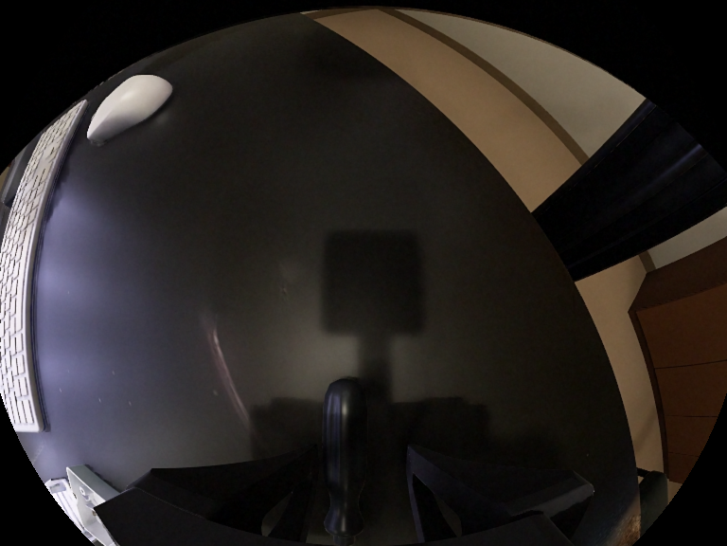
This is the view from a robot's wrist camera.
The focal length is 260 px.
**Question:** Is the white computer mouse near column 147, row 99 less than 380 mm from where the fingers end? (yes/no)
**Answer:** yes

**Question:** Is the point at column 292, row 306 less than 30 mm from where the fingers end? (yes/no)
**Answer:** no

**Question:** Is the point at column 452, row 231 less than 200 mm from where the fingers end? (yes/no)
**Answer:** yes

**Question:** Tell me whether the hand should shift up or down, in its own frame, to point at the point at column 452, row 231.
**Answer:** up

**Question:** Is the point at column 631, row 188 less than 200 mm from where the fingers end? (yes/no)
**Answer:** no

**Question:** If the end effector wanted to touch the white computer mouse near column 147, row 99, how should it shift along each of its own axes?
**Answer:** 190 mm to the left, then 233 mm up, then 23 mm forward

